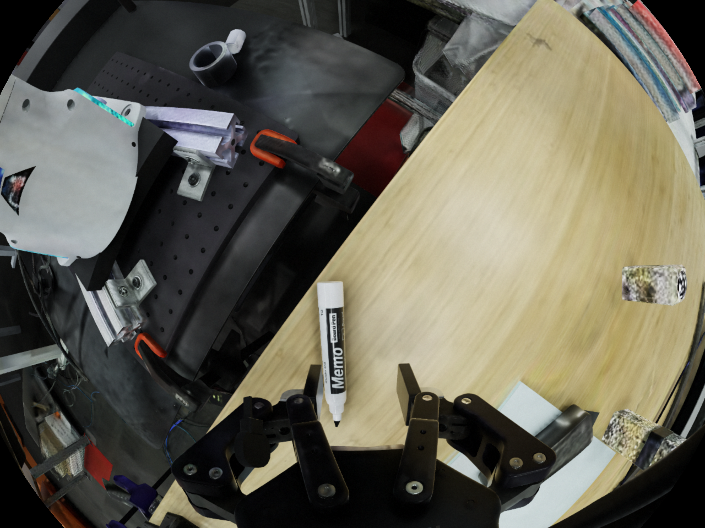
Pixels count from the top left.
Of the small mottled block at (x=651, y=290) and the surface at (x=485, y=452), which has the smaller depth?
The surface at (x=485, y=452)
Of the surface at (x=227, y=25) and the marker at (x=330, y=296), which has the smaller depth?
The marker at (x=330, y=296)
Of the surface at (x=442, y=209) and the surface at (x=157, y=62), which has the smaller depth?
The surface at (x=442, y=209)
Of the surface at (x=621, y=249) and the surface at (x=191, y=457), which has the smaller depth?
The surface at (x=191, y=457)
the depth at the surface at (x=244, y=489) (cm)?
19.4 centimetres
